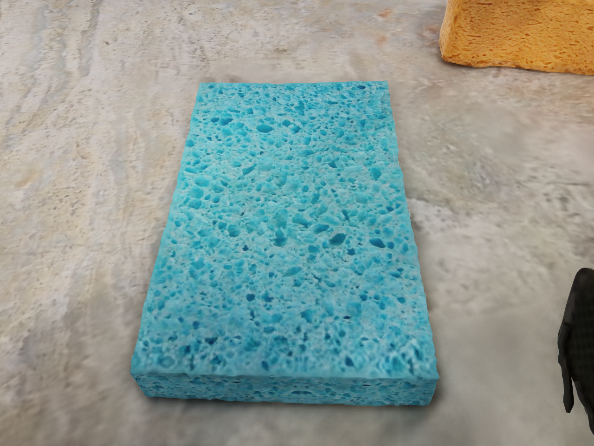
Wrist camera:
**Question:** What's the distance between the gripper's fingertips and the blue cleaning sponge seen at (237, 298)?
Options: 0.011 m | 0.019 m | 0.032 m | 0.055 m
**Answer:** 0.055 m

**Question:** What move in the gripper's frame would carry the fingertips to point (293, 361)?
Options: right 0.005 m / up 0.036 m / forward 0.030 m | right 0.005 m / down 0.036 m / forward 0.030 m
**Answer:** right 0.005 m / down 0.036 m / forward 0.030 m

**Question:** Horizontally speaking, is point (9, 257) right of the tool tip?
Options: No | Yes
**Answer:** No

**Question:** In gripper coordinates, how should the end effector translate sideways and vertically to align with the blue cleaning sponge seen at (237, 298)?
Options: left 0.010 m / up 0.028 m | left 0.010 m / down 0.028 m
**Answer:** left 0.010 m / down 0.028 m

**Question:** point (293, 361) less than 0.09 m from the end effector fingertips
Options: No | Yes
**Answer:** Yes

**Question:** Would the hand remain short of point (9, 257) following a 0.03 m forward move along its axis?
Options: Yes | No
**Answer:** Yes

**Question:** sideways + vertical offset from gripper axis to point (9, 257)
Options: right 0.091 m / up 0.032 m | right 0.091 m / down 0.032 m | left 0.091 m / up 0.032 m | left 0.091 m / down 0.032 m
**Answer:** left 0.091 m / down 0.032 m

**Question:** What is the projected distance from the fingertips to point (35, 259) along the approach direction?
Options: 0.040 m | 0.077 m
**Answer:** 0.077 m

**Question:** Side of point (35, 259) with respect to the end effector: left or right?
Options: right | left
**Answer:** left

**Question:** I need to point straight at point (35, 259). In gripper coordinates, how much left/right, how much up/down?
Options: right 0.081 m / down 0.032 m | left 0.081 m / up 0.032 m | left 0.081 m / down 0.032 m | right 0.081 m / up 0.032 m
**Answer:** left 0.081 m / down 0.032 m

